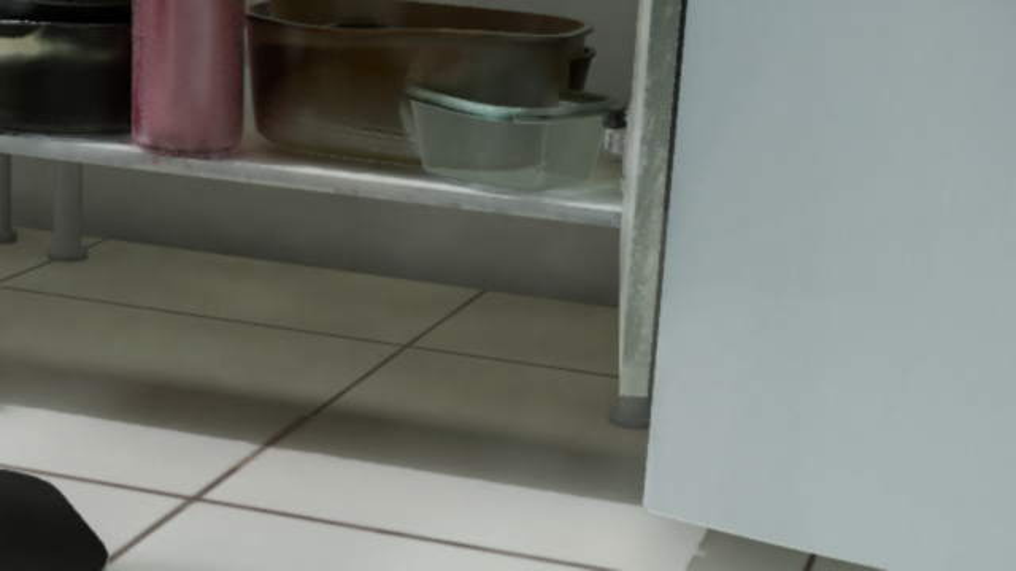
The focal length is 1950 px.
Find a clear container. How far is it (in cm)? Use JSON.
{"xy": [484, 154], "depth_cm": 149.9}
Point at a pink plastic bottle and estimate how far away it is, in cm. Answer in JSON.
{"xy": [180, 43], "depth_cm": 152.3}
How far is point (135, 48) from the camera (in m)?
1.547
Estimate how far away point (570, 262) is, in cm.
209.2
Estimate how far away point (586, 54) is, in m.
1.617
